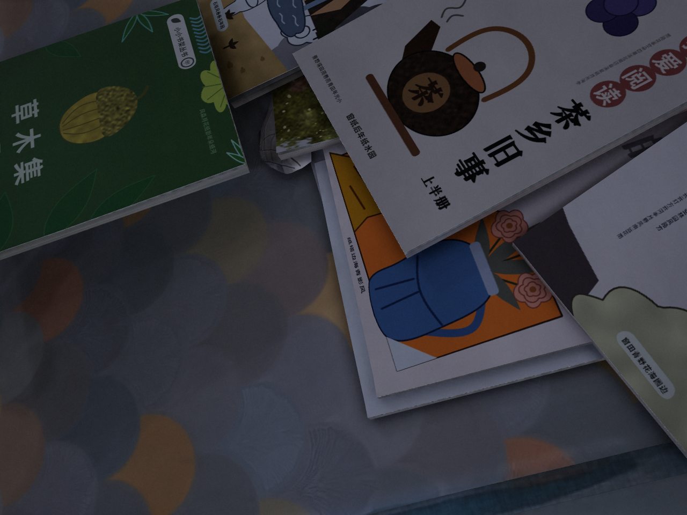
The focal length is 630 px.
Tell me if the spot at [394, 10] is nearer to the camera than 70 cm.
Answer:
Yes.
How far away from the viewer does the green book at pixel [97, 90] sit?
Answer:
Looking through the camera, the green book at pixel [97, 90] is about 39.9 cm away.
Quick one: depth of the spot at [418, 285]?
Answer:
The spot at [418, 285] is at a depth of 34.3 cm.
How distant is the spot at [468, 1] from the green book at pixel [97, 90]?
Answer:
Straight-line distance, the green book at pixel [97, 90] to the spot at [468, 1]: 23.8 cm.
